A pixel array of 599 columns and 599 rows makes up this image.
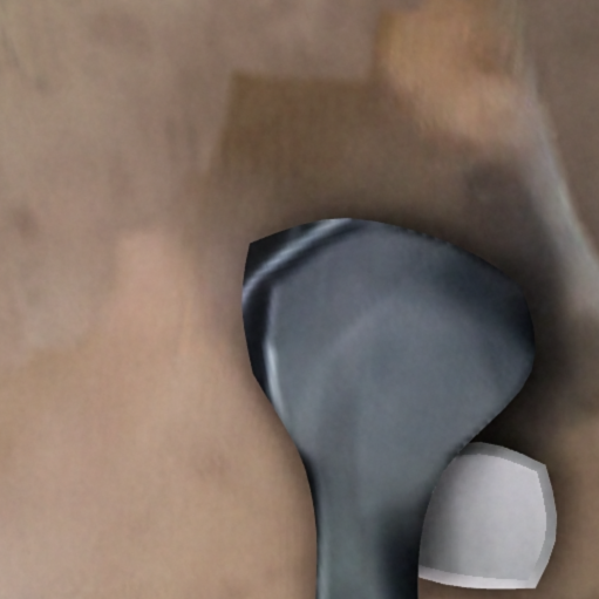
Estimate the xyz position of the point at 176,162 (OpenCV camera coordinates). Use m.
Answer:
(-0.020, -0.023, 0.176)

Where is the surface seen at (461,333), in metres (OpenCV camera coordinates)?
(0.025, 0.005, 0.161)

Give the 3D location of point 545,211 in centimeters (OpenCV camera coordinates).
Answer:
(4.0, -1.4, 17.2)

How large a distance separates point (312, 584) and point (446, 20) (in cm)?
9.5

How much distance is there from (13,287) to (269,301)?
0.138 feet

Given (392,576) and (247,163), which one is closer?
(392,576)

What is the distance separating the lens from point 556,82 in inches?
6.92

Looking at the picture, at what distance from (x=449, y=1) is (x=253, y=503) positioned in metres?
0.090

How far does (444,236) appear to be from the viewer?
0.172 m

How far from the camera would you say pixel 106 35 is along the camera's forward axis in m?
0.180

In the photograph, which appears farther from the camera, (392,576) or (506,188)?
(506,188)

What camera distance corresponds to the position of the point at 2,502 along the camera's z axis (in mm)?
167

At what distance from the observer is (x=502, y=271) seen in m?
0.166

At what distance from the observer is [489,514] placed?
157mm

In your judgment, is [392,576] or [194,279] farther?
[194,279]

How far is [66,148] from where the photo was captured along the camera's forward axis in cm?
17.7

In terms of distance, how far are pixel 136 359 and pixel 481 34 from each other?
7.9 centimetres

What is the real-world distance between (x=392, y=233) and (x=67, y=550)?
7.1cm

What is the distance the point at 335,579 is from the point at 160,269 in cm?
5.8

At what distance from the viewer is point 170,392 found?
0.555 feet

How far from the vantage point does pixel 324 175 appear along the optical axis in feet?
0.573
